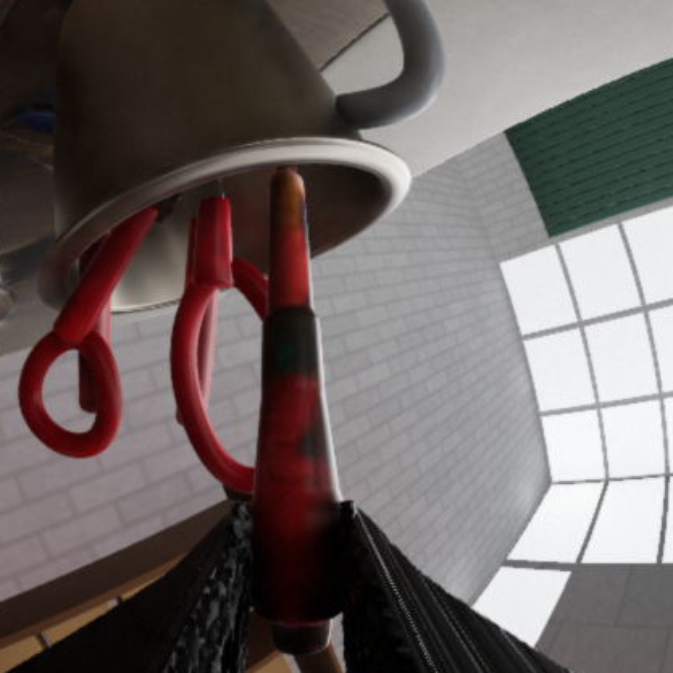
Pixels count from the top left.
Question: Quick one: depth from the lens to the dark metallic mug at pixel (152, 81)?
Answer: 9.5 cm

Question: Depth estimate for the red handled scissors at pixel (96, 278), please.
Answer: 11.9 cm

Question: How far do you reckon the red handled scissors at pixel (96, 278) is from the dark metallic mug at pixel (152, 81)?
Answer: 6.5 cm

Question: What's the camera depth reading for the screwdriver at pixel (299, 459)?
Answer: 8.6 cm

